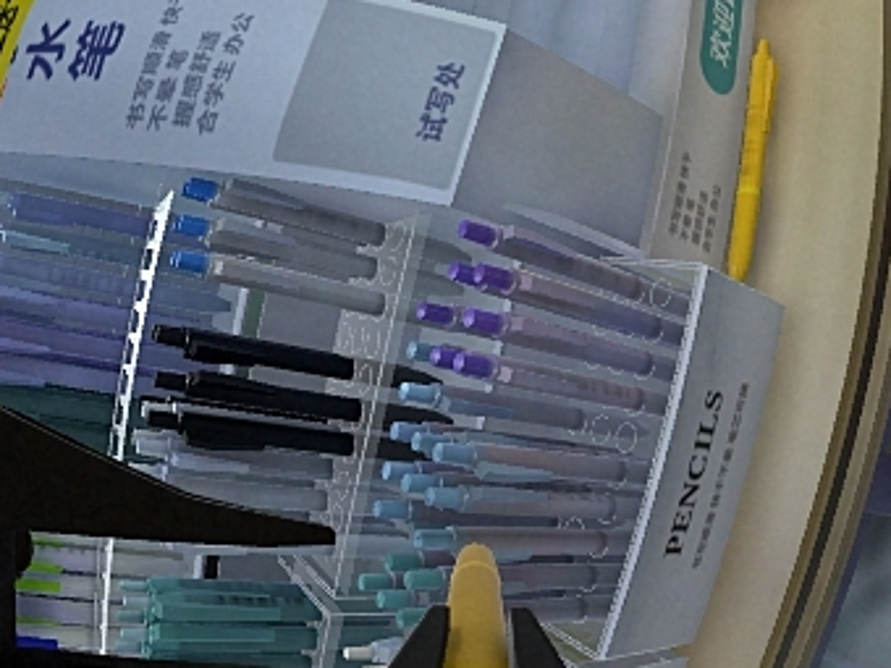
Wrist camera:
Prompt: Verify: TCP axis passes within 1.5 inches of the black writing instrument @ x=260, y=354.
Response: No.

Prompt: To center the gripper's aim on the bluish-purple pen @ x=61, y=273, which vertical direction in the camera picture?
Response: That's a move up.

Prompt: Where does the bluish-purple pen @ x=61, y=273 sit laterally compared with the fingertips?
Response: Best guess: 7.8 inches to the left.

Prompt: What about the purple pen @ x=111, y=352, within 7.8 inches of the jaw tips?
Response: No.

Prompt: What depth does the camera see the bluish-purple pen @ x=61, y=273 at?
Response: I'd say 11.4 inches.

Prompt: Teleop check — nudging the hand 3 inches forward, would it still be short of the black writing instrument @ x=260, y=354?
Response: Yes.

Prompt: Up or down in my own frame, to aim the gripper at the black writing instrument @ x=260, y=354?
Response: Go down.

